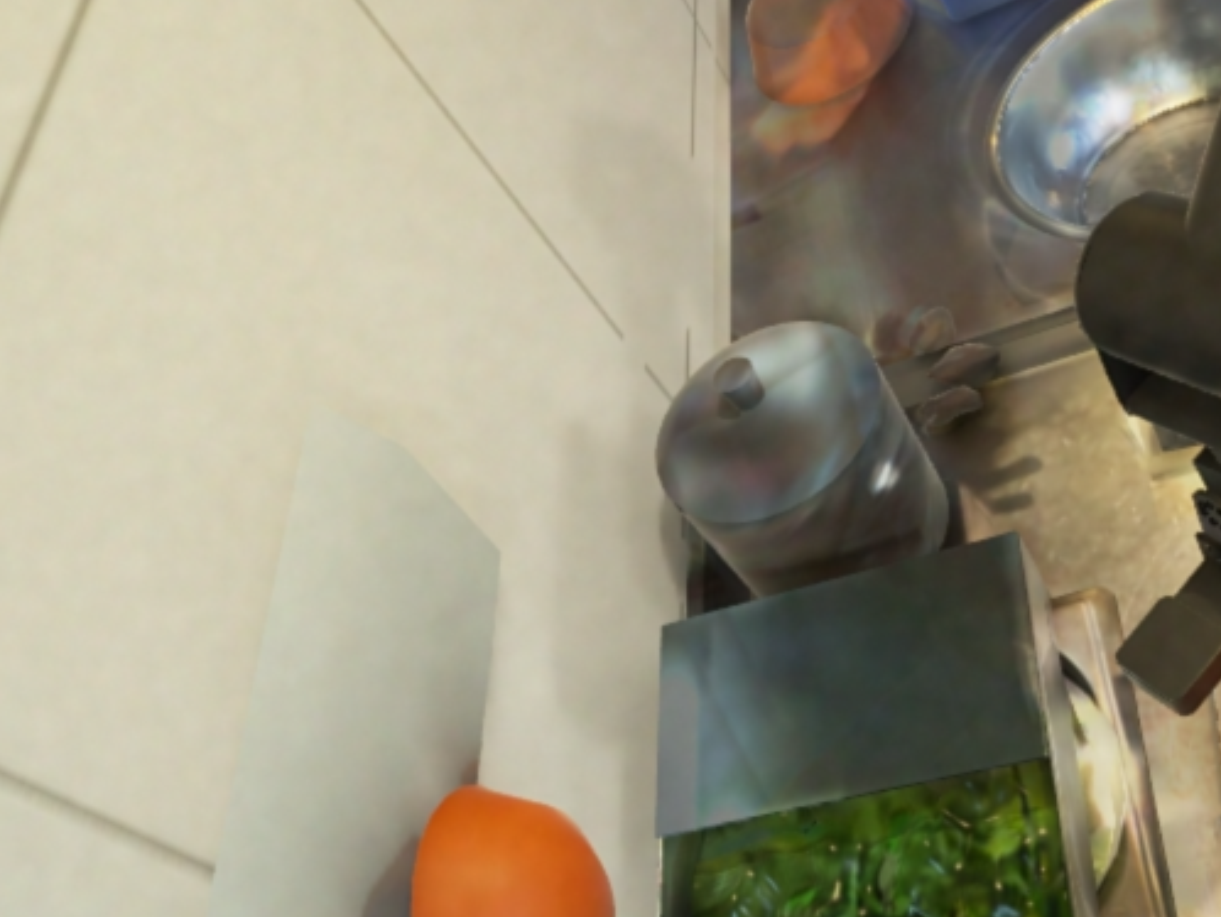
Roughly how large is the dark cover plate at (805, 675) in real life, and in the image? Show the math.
Actual span ≈ 24.6 cm
Edge pixels: (657, 722), (1031, 644)
Span in the image = √((1031 - 657)² + (722 - 644)²) = 382 px
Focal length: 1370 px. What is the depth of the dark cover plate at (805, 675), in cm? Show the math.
Depth = focal length × actual span / span in the image = 1370 × 24.6 / 382 = 88.2 cm
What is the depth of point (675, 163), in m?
1.29
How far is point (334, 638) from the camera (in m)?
0.64
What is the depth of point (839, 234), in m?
1.32
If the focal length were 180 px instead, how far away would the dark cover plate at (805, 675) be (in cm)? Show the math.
Depth = focal length × actual span / span in the image = 180 × 24.6 / 382 = 11.6 cm
